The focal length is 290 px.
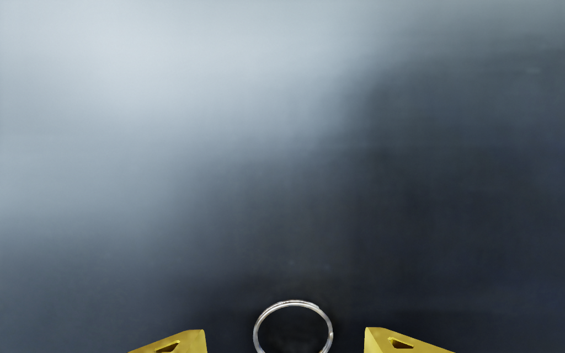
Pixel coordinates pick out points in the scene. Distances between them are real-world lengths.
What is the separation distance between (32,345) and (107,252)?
0.170 feet

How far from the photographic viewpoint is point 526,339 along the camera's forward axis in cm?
10.2

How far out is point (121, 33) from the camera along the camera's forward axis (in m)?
0.084

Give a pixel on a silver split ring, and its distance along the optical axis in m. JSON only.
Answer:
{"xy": [261, 318], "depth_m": 0.098}

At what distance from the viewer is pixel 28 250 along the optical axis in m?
0.101

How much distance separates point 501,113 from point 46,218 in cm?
14.9

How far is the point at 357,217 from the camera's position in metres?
0.094

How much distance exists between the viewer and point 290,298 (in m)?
0.101

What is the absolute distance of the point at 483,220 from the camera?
0.093 metres

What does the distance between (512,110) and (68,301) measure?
16.1cm

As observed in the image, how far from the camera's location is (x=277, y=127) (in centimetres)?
8.9

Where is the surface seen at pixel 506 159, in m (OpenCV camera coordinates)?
(0.069, -0.005, 0.088)

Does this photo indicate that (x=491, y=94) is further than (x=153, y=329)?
No

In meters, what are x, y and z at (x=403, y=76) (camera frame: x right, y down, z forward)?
(0.035, -0.029, 0.084)

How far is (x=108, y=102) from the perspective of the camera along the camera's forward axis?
89mm

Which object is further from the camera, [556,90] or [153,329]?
[153,329]

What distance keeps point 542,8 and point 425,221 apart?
0.067 meters
